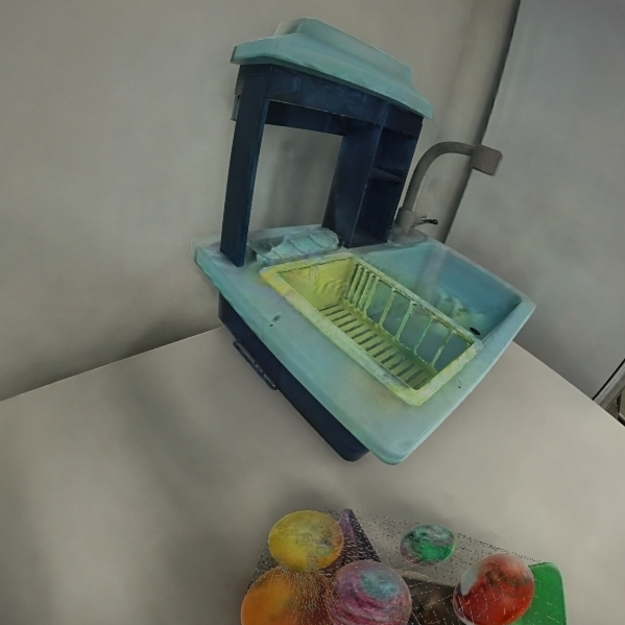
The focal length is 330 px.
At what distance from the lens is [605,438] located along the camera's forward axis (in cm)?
34.4

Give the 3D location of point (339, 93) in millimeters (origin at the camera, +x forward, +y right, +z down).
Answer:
(250, 23, -197)

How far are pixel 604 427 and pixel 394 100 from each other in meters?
0.577

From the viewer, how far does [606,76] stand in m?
0.283

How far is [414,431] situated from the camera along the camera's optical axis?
0.181 m

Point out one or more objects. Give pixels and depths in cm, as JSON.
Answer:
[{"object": "blue plastic toy sink", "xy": [319, 82], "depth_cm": 23.1}]

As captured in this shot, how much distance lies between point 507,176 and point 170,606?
2.389ft

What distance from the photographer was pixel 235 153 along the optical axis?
0.254 metres

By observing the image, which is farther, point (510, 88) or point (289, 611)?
point (510, 88)

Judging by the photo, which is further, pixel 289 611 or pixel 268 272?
pixel 268 272

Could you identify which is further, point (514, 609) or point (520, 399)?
point (520, 399)

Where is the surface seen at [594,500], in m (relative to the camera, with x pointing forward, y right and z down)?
(0.250, 0.344, 0.233)

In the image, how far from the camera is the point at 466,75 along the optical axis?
18.82 inches

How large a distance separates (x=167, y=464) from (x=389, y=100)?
0.410 metres

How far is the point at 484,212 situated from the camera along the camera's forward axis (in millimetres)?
557

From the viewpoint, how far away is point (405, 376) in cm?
30.5

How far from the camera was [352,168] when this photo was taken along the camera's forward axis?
0.350m

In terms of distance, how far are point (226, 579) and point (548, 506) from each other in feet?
1.060
